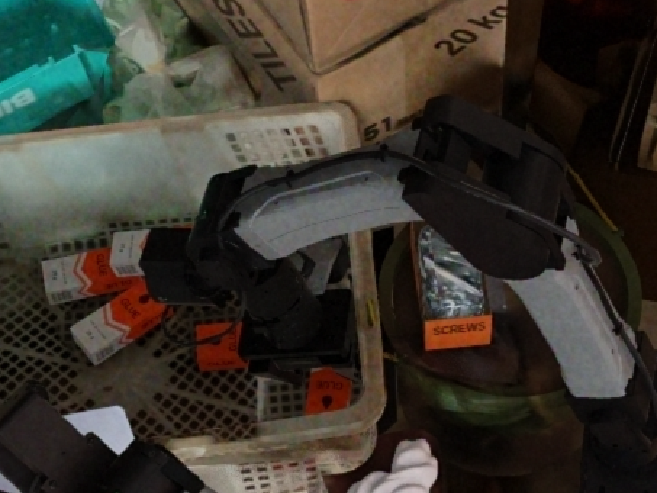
Kindly provide the distance between the loose glue boxes @ column 115, row 329 and the teal plastic bin @ column 29, row 63. In cm, please.
Around 32 cm, point to point.

Kindly provide the distance between pixel column 348, row 121 and pixel column 15, row 38. In cm, please.
Around 41 cm, point to point.

Kindly provide the distance between pixel column 84, row 274 and pixel column 447, row 225. In cm, please.
Around 54 cm, point to point.

Kindly provide the distance between pixel column 390, row 176 and pixel column 612, row 448. In cm, please.
Around 41 cm, point to point.

From the camera's point of view, which is nearer: pixel column 390, row 176 or the teal plastic bin @ column 29, row 63?
I'd say pixel column 390, row 176.

What is the distance between the camera and the loose glue boxes @ column 115, row 329 (cm)?
I'd estimate 157 cm.

From the camera's point of view, is pixel column 84, row 274 more than 200 cm away? (yes/no)
No.

At what distance from the camera does pixel column 612, row 448 appear (cm)?
The camera is 144 cm from pixel column 612, row 448.

